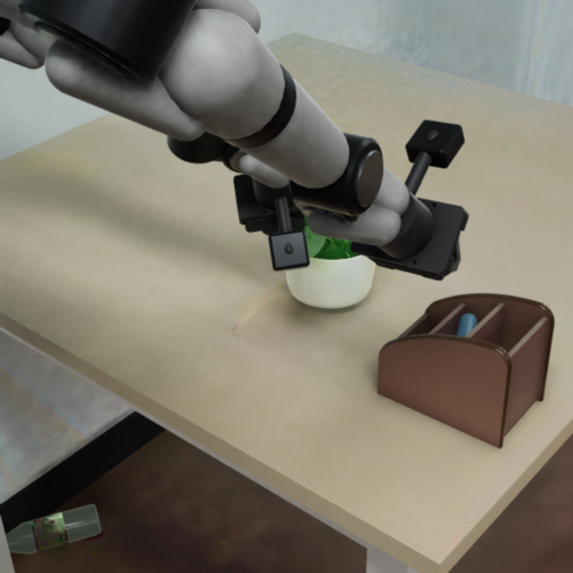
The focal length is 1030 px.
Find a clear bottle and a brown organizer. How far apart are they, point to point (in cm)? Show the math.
Clear bottle: pixel (59, 530), depth: about 196.9 cm
Brown organizer: pixel (465, 384), depth: about 107.8 cm
Offset in the image plane: about 71.8 cm
Depth offset = 196.9 - 107.8 = 89.1 cm
Total distance = sqrt(offset in the image plane^2 + depth offset^2) = sqrt(71.8^2 + 89.1^2) = 114.4 cm
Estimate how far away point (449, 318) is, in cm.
113.4
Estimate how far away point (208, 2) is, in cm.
62.2
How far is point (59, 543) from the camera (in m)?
1.98
